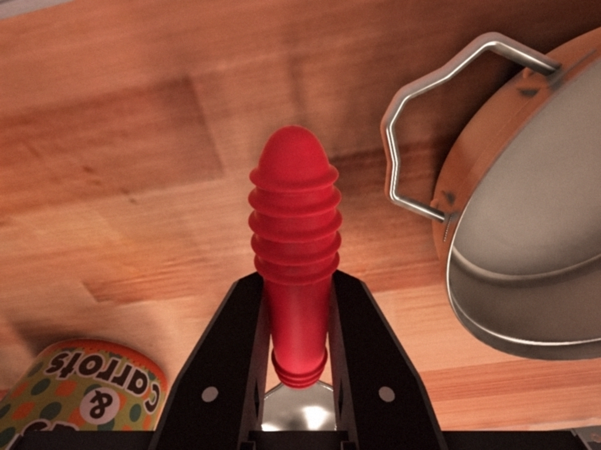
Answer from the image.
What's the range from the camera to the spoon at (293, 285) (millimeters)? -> 68
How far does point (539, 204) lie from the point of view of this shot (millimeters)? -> 109
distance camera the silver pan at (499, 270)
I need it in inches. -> 4.9
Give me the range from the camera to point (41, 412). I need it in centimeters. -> 11.6
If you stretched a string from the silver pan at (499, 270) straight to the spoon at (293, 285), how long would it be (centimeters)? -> 10.2
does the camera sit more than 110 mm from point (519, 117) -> No.
